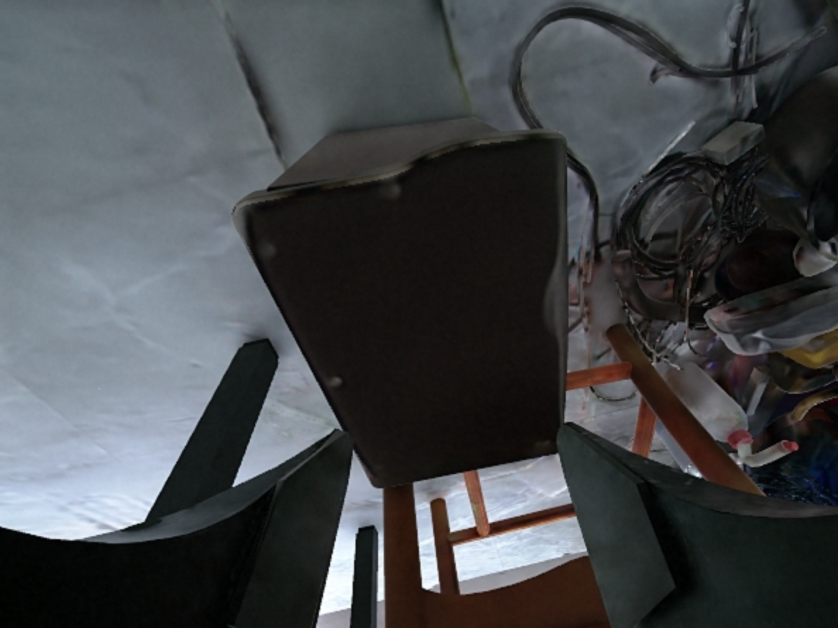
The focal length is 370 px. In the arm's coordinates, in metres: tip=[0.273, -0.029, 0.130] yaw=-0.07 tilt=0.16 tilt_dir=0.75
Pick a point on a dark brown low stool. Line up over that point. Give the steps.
Dark brown low stool: pixel (422, 284)
Where the gripper would land: (422, 264)
Gap right in the image ~ -0.001 m
Gap up in the image ~ -0.016 m
Image right, in the arm's axes = (cos(yaw), sin(yaw)) = (cos(-0.07), sin(-0.07)) = (0.998, -0.070)
Image up, in the arm's axes = (-sin(yaw), cos(yaw)) = (0.070, 0.998)
Move = gap right * image right + gap up * image up = -0.001 * (0.998, -0.070) + (-0.016) * (0.070, 0.998) = (-0.002, -0.016) m
Goal = tip + move = (0.273, -0.029) + (-0.002, -0.016) = (0.271, -0.045) m
Length of the move = sqrt((-0.002)**2 + (-0.016)**2) = 0.016 m
Lined up before the move (within 0.02 m)? 0.016 < 0.02, so yes
